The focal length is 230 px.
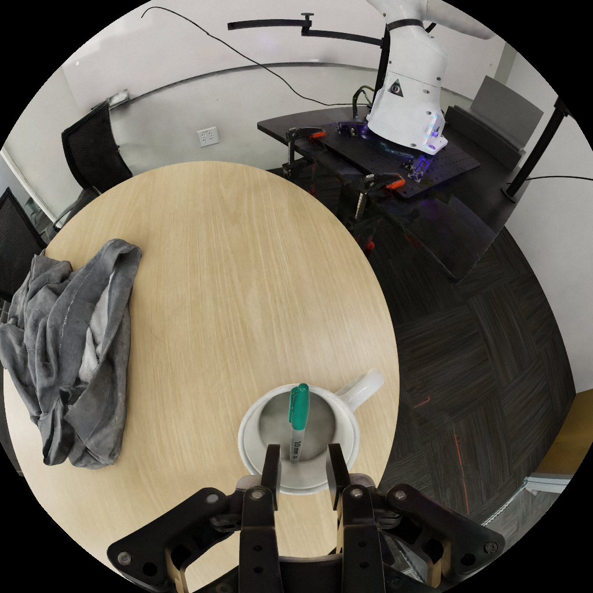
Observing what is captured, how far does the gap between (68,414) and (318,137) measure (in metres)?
0.649

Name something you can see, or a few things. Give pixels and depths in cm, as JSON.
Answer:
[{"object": "marker pen", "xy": [297, 441], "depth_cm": 17.2}, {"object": "grey cloth", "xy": [81, 410], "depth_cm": 16.3}]

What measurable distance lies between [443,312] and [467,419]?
618mm

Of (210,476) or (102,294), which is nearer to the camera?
(210,476)

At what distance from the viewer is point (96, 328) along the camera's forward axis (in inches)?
10.15

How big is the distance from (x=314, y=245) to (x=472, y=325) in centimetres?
126.2

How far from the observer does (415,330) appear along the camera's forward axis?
105.3cm

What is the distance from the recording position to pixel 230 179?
1.362 ft

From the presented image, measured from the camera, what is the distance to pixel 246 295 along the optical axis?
0.301 meters

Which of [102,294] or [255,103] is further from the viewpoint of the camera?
[255,103]

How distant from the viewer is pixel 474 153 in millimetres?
494

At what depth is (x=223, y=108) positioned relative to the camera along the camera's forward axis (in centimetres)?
95.1

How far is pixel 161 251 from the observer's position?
0.334 metres

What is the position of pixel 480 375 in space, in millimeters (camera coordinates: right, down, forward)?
(1026, 441, 925)

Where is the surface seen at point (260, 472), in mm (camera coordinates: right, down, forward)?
(-27, 133, 135)

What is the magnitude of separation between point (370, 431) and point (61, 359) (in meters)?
0.453

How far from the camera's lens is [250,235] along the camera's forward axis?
346mm

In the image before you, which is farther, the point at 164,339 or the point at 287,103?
the point at 287,103
